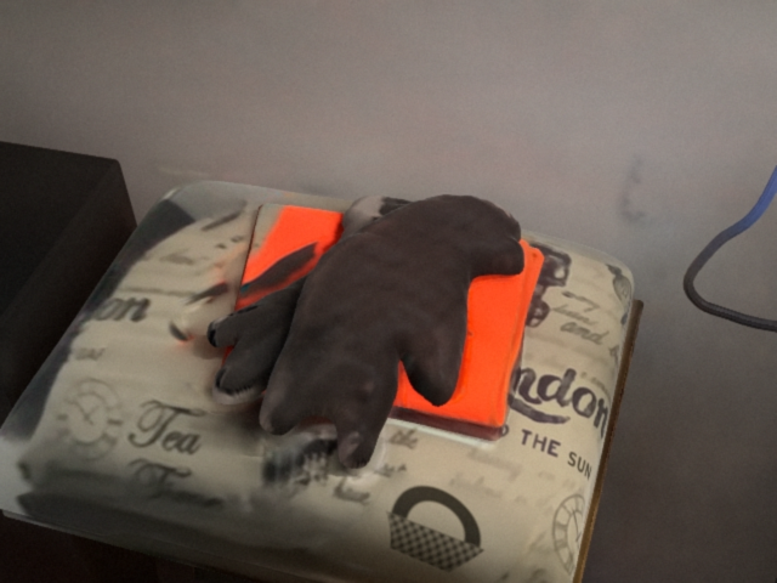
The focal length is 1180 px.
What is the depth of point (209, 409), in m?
0.803
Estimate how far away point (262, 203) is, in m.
0.954
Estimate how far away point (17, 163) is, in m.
1.092
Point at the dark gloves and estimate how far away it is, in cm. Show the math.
Position in the image: (436, 247)
Endpoints: (308, 275), (461, 362)
Size in the image = √((461 − 308)² + (362 − 275)²) = 176 px
Physical size ≈ 12.1 cm
Depth = focal length × physical size ÷ size in the image = 1180 × 12.1 ÷ 176 = 81.1 cm
